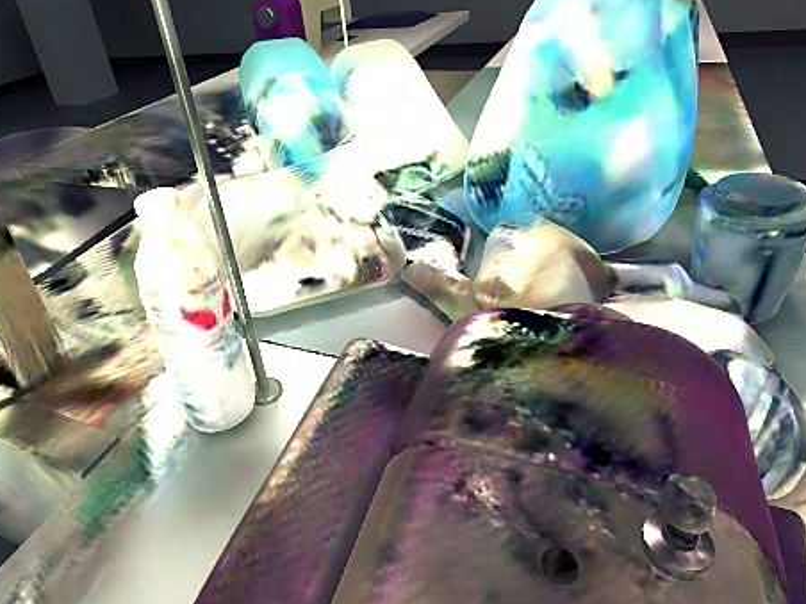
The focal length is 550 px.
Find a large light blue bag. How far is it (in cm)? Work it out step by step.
Pixel: (557, 154)
Edge pixels: (499, 71), (696, 109)
Size in pixels = sqrt((696 - 499)^2 + (109 - 71)^2) = 201 px
Physical size ≈ 20.7 cm
Depth = focal length * physical size / size in pixels = 550 * 20.7 / 201 = 56.6 cm
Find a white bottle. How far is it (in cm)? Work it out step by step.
Pixel: (191, 282)
Edge pixels: (153, 333), (233, 309)
Size in pixels = sqrt((233 - 153)^2 + (333 - 309)^2) = 84 px
Physical size ≈ 6.3 cm
Depth = focal length * physical size / size in pixels = 550 * 6.3 / 84 = 41.2 cm
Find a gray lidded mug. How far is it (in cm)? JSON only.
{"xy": [719, 266], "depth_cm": 49.9}
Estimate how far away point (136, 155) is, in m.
1.191
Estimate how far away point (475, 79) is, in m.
1.410
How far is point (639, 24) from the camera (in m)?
0.530
